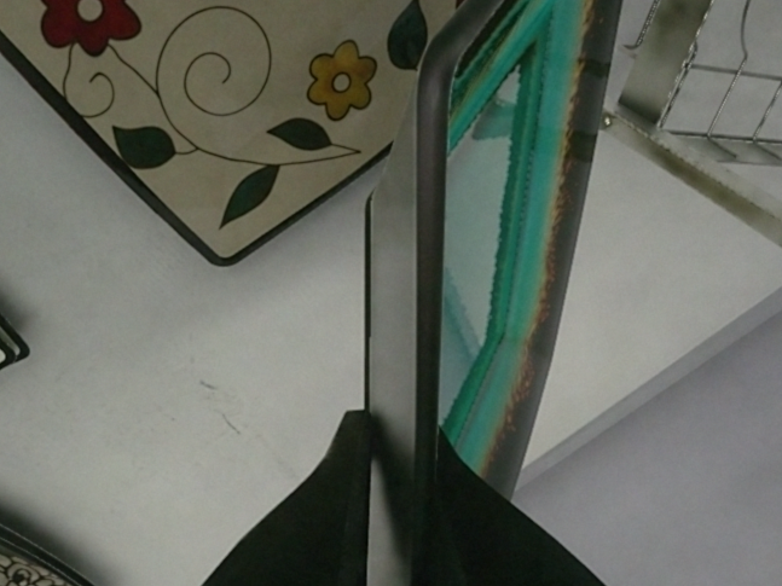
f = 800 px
I want to know how far the silver metal dish rack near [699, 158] is from the camera. (in mm) Number only.

354

Vertical offset of the silver metal dish rack w.r.t. gripper axis, gripper frame. (in mm) Number only. Use signs: + is up.

+55

how far sideways is the silver metal dish rack from the tool tip
(in mm) Number only. Positive means right.

+142

